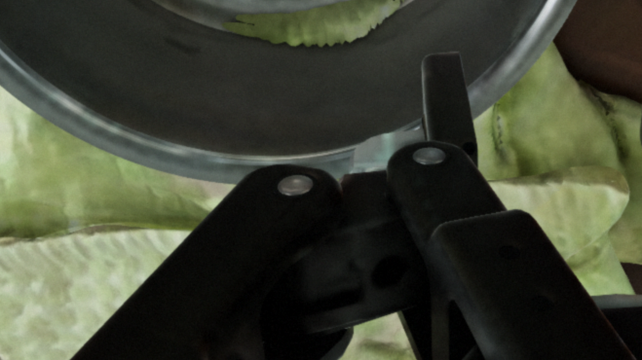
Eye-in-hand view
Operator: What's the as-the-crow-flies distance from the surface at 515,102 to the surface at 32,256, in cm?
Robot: 17.0 centimeters
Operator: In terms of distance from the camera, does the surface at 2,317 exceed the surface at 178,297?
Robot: yes
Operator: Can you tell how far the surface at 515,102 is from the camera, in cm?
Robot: 30.7 centimeters
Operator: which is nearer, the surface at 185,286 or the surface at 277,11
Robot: the surface at 185,286
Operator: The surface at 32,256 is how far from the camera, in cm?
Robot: 31.6 centimeters
